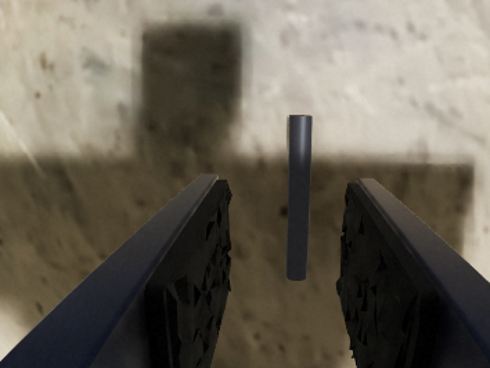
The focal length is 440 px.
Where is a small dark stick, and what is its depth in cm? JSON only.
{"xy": [299, 205], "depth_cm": 11.4}
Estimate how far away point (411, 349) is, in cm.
4.1
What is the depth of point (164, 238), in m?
0.051
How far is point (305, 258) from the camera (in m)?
0.119
